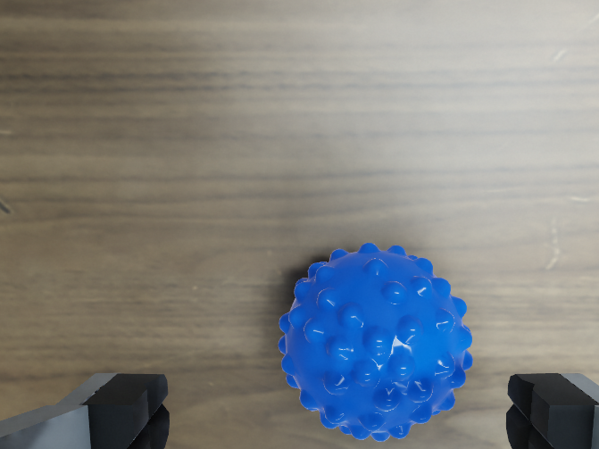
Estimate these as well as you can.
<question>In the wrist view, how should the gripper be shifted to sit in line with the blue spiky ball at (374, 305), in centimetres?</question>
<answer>1.1 cm to the right and 1.7 cm up.</answer>
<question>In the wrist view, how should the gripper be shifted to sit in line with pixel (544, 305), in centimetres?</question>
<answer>8.3 cm to the right and 0.4 cm up.</answer>
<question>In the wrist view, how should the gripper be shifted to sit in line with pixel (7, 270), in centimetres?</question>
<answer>12.7 cm to the left and 1.8 cm up.</answer>
